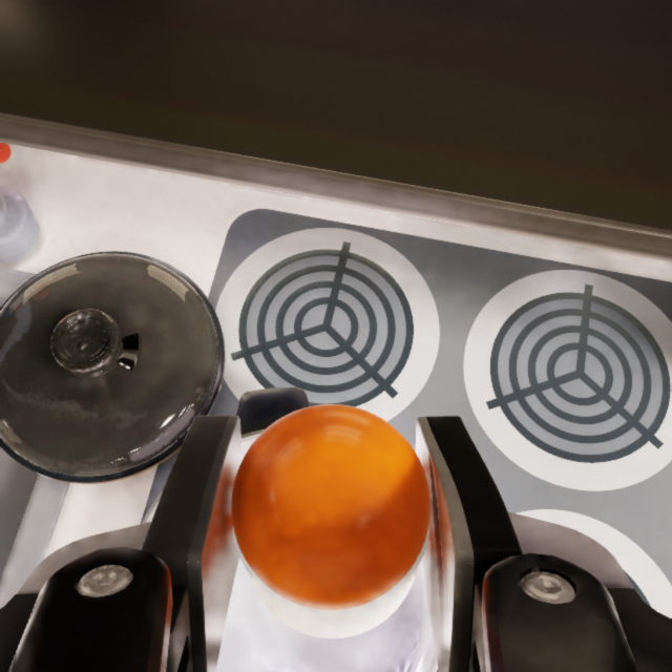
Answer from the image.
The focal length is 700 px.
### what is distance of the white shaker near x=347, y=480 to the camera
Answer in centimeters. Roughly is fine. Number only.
9

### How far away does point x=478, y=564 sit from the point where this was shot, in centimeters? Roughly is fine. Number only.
7

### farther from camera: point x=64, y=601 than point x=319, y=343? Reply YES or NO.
NO

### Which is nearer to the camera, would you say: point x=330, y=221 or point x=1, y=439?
point x=1, y=439

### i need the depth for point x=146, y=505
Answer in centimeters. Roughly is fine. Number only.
33

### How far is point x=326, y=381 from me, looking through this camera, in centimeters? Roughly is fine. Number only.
35

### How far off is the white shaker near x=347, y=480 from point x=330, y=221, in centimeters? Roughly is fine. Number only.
31

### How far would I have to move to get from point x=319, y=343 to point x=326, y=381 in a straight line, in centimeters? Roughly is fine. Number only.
2

